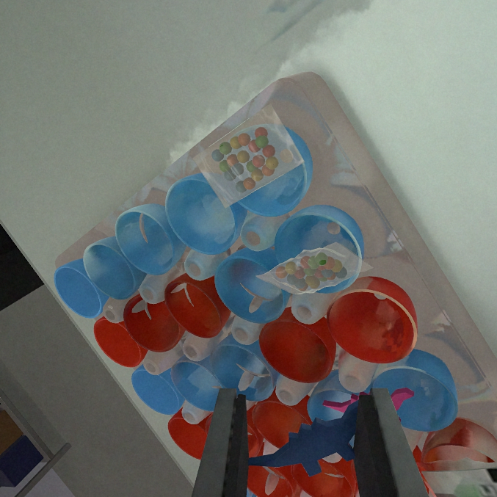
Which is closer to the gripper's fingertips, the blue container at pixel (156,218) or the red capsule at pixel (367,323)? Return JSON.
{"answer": "red capsule"}
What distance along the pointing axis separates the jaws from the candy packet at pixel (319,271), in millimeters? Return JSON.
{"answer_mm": 28}
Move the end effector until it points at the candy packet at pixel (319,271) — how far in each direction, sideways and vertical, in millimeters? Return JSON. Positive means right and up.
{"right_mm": 6, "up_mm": 28}
